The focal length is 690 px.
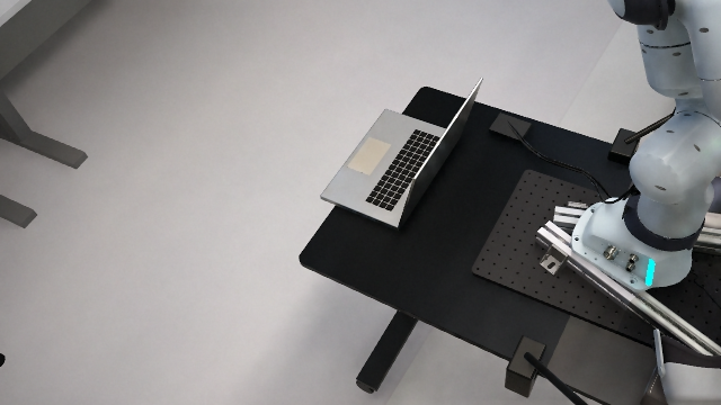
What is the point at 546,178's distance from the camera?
1.56 metres

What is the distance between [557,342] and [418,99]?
0.73 meters

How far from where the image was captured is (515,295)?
4.613ft

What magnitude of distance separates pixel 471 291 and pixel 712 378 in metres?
0.47

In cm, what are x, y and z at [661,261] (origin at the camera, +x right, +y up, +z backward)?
(54.6, -10.7, -125.7)

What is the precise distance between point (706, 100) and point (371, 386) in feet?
4.41

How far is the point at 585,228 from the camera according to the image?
138.1cm

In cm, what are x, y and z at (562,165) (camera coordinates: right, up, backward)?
(44.5, 8.1, -152.7)

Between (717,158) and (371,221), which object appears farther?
(371,221)

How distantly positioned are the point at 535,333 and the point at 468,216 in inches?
12.17

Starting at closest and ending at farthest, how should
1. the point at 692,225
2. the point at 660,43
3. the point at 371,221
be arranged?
the point at 660,43 → the point at 692,225 → the point at 371,221

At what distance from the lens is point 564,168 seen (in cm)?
158.5

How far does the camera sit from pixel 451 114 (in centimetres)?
173.0

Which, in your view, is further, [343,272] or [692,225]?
[343,272]

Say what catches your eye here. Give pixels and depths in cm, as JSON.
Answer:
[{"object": "laptop", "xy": [386, 161], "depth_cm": 164.4}]

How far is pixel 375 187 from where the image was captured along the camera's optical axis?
159.9cm

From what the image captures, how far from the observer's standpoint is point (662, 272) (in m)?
1.28

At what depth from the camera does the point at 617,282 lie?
4.424 ft
